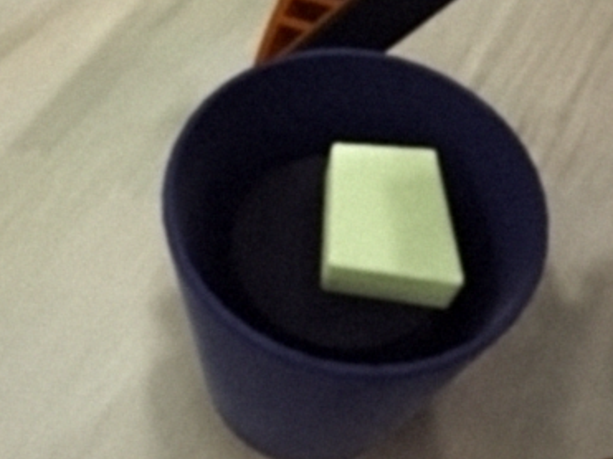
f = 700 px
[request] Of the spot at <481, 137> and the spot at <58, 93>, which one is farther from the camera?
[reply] The spot at <58, 93> is the farther one.
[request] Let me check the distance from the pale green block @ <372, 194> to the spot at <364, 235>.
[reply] About 10 millimetres apart.
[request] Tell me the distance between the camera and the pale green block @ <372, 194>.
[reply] I'd estimate 141 millimetres.
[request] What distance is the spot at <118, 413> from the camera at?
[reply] 196 millimetres or so.
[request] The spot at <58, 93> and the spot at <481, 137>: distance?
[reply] About 166 millimetres apart.
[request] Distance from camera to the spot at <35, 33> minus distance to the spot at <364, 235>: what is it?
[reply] Approximately 132 millimetres.
